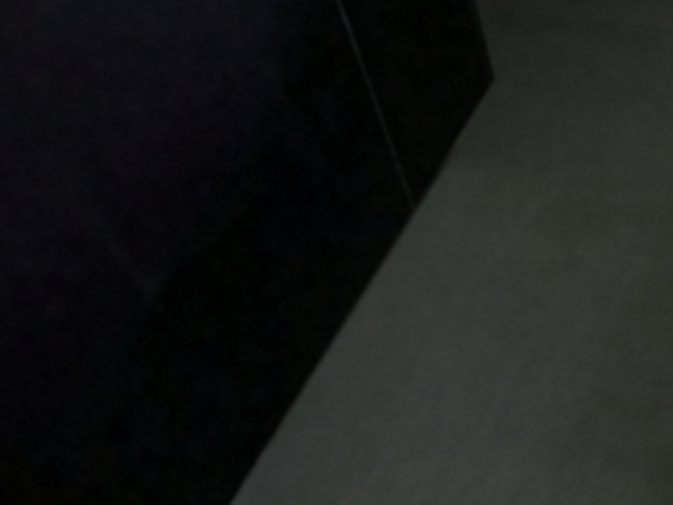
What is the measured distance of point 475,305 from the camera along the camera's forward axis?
9.529ft

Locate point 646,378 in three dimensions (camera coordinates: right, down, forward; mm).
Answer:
(887, 353, 2497)

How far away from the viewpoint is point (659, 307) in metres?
2.655

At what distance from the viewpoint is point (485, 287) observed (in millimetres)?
2943

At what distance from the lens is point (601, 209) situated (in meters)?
3.017

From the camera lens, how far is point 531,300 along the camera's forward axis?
9.328ft

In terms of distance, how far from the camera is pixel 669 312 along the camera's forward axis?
262.9 centimetres

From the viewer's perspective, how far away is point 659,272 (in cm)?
274.9

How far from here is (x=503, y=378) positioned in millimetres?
2669

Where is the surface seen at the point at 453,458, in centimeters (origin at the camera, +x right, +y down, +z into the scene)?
(33.3, 57.7, 253.4)

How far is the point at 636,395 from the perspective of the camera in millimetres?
2469
